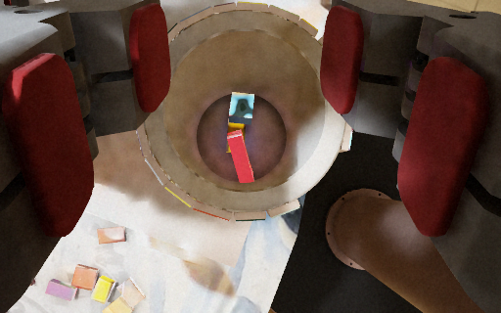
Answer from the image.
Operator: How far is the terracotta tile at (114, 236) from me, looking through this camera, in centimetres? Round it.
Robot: approx. 31 centimetres
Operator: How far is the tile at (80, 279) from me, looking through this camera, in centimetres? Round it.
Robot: approx. 30 centimetres
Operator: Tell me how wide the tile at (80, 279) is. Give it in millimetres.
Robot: approx. 19 millimetres
